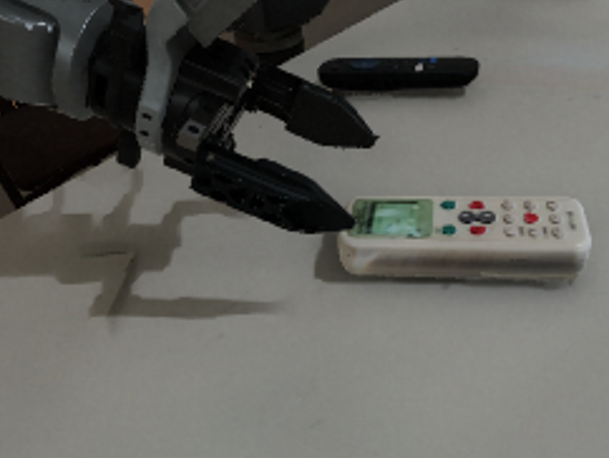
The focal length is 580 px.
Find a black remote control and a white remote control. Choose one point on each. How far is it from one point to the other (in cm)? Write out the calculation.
Black remote control: pixel (459, 69), depth ~ 48.3 cm
White remote control: pixel (507, 222), depth ~ 30.9 cm
Difference across the image ~ 15.7 cm
Depth difference = 48.3 - 30.9 = 17.4 cm
Total distance = sqrt(difference across the image**2 + depth difference**2) = sqrt(15.7**2 + 17.4**2) = 23.4 cm
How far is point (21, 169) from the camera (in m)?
1.301
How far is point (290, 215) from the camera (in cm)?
27.3
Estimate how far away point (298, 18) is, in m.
0.658
